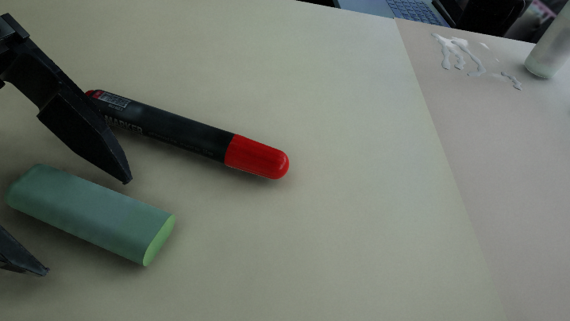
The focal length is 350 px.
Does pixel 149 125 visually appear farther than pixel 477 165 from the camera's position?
No

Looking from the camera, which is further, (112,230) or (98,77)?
(98,77)

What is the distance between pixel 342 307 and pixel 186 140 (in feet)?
0.39

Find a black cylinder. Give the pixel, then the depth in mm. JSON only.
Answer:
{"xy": [480, 21], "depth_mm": 494}

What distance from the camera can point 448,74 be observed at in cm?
33.9

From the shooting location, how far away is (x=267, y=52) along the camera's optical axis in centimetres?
30.7

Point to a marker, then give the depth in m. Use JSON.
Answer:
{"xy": [206, 146], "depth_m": 0.199}

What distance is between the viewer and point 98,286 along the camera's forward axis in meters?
0.15

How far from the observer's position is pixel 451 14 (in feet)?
2.52

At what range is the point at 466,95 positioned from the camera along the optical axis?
31.8 centimetres

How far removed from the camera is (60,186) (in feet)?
0.54

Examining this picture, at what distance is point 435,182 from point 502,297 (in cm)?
7.6

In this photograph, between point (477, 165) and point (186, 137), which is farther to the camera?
point (477, 165)

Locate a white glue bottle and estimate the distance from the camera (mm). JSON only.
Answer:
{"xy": [552, 53], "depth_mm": 347}

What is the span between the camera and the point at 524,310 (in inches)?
7.19

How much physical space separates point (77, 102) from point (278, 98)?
0.14 meters

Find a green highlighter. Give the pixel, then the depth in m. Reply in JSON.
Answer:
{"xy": [99, 217], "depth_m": 0.157}

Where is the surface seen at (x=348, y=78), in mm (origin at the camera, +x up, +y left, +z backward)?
(70, -54, -302)

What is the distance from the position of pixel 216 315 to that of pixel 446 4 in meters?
0.85

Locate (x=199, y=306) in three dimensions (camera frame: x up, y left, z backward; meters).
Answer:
(-0.063, 0.037, -0.154)

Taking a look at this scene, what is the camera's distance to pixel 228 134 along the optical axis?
201 millimetres
